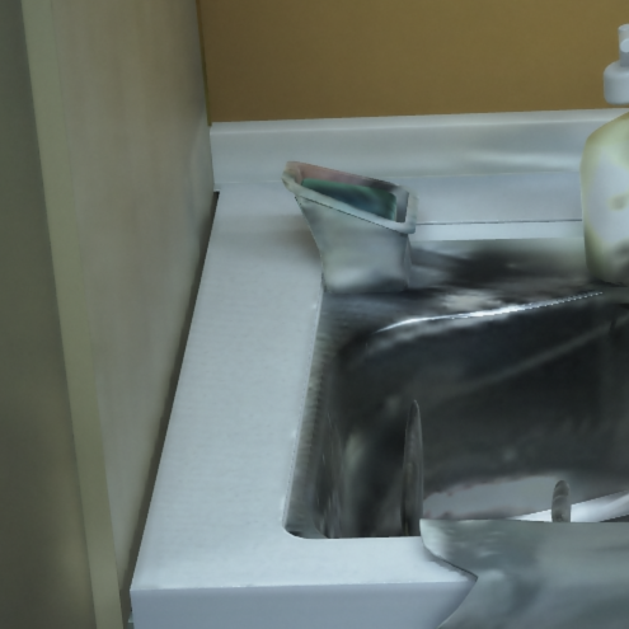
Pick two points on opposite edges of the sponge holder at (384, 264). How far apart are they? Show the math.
Actual span ≈ 9.5 cm
Edges: (338, 293), (351, 174)
Apparent span = √((351 - 338)² + (293 - 174)²) = 120 px
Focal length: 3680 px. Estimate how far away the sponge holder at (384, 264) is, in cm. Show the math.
Depth = focal length × actual span / apparent span = 3680 × 9.5 / 120 = 291.3 cm
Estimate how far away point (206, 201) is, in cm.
286.8
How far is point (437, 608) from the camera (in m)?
2.368
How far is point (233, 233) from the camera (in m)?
2.828
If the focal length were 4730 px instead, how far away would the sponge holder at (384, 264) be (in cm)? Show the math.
Depth = focal length × actual span / apparent span = 4730 × 9.5 / 120 = 374.5 cm
